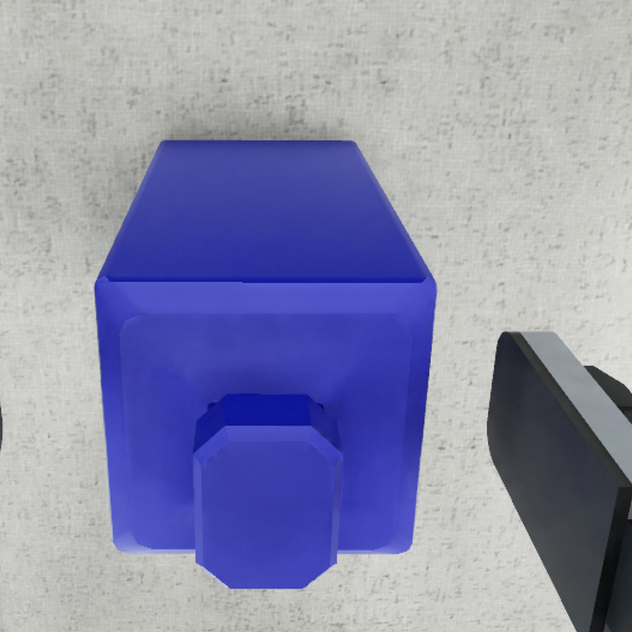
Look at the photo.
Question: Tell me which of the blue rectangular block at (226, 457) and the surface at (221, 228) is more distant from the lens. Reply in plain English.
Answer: Comparing the blue rectangular block at (226, 457) with the surface at (221, 228), the object at greater depth is the surface at (221, 228).

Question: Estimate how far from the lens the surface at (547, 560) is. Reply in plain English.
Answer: The distance between the camera and the surface at (547, 560) comes out to 10cm.

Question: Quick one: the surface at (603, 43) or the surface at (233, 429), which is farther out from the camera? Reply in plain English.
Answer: Seen from the camera, of the surface at (233, 429) and the surface at (603, 43) the further one is the surface at (603, 43).

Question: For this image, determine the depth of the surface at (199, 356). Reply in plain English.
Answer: Relative to the camera, the surface at (199, 356) sits at a depth of 10cm.

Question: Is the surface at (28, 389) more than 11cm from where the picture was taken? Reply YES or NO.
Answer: YES

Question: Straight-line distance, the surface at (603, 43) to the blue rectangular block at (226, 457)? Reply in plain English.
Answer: The blue rectangular block at (226, 457) lies at a distance from the surface at (603, 43) of about 13cm.

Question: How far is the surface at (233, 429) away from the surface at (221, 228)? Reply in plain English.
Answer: The 3D distance between the surface at (233, 429) and the surface at (221, 228) comes to 4cm.

